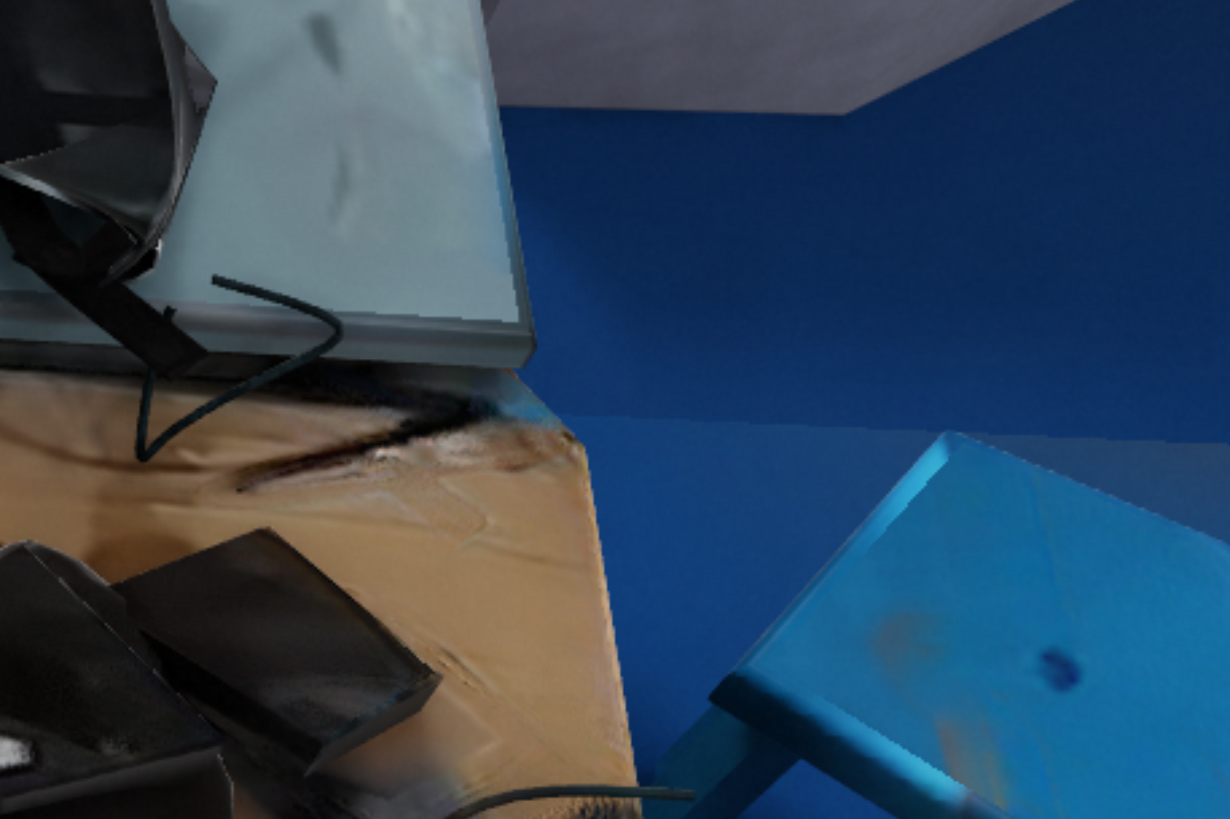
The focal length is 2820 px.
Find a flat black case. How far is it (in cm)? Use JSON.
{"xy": [253, 680], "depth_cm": 112.8}
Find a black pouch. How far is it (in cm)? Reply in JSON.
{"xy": [111, 89], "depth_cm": 123.3}
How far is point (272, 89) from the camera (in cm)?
125.9
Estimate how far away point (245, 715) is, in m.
1.136
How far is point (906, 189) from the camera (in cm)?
233.6
